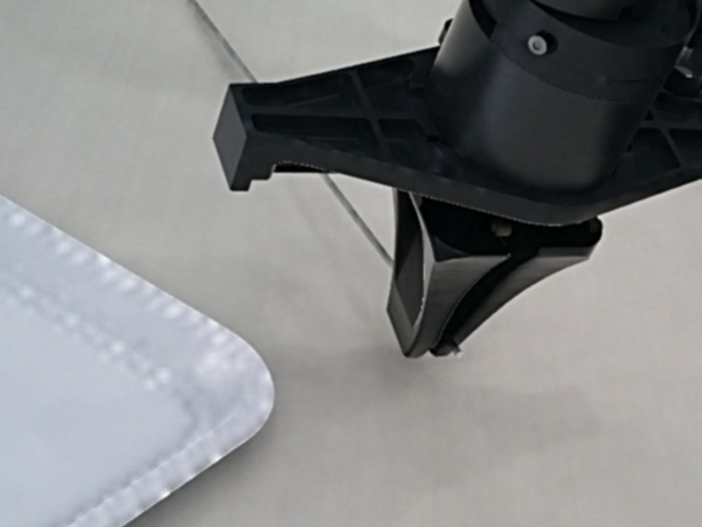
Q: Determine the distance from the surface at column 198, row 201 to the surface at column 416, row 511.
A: 0.165 m
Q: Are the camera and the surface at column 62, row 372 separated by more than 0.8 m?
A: No
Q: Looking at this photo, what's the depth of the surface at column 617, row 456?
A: 0.464 m
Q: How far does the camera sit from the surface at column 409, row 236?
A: 0.457 m
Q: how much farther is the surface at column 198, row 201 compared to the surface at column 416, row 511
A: 0.118 m
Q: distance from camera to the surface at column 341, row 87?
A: 0.405 m
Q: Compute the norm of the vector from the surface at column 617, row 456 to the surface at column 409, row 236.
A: 0.095 m
